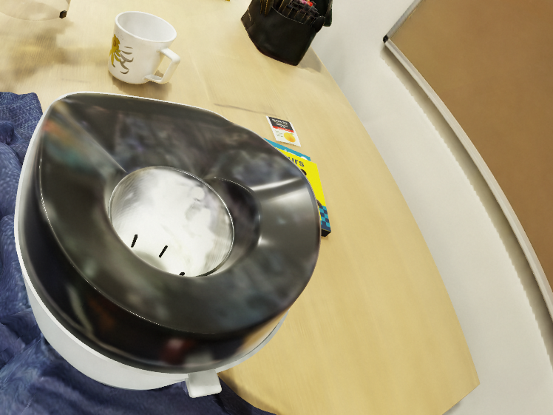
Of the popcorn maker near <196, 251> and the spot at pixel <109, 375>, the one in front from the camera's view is the spot at pixel <109, 375>.
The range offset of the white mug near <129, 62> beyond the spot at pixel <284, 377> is 9.5 cm.
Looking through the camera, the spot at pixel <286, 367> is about 36.1 cm away.
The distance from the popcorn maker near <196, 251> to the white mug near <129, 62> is 37.6 cm.
